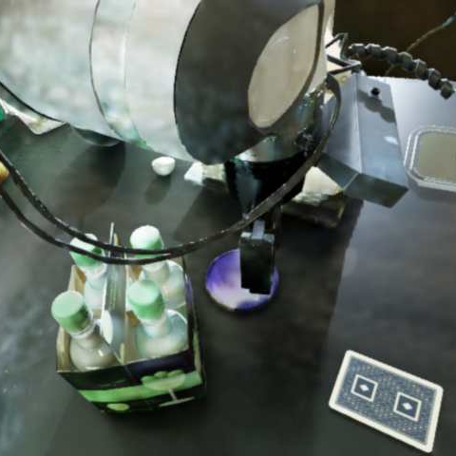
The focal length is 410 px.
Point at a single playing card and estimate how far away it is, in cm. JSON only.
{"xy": [408, 402], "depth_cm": 38.0}
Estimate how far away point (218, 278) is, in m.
0.497
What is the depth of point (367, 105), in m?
0.321
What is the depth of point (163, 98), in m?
0.167
